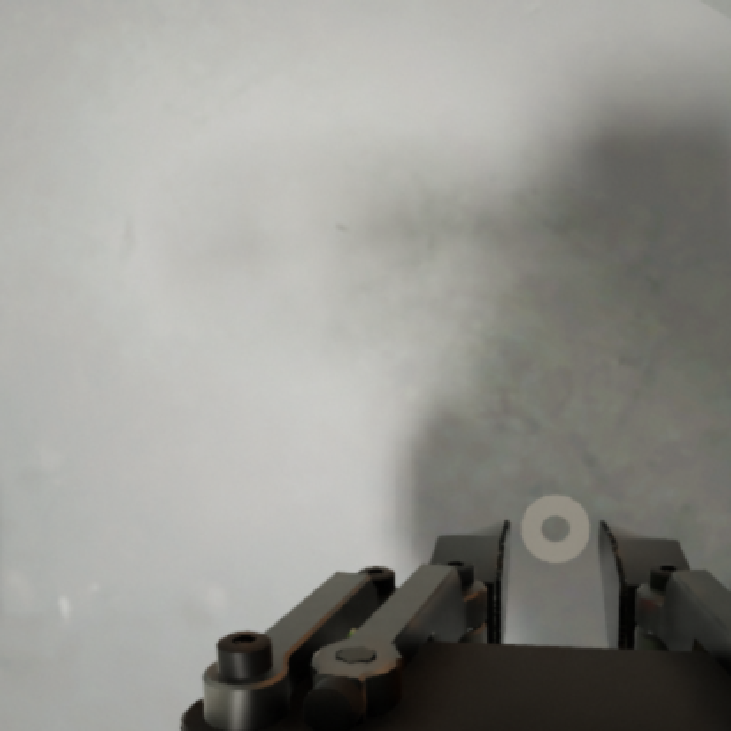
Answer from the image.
I'm wondering whether the washer at (579, 519) is less wide than 3 centimeters.
yes

